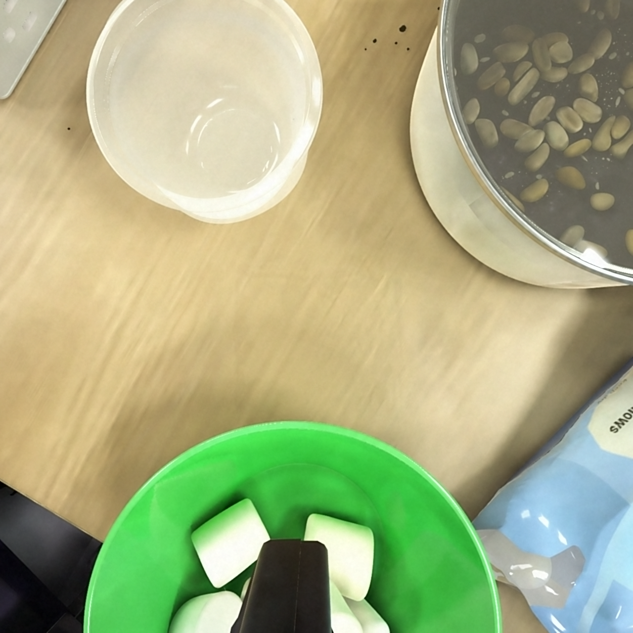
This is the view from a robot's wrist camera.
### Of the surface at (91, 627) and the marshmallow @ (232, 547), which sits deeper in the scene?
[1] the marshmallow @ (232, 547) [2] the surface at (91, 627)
1

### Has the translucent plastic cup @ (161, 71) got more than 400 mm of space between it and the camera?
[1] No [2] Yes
1

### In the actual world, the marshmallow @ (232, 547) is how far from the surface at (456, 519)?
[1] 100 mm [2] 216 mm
1

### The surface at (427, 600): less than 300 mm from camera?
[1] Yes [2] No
1

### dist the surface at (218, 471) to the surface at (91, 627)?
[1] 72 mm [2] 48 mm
1

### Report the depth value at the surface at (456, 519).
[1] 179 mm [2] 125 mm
1

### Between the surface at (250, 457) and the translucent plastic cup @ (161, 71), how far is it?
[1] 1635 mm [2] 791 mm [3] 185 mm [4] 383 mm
3

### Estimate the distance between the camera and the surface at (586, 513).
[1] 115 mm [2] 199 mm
2

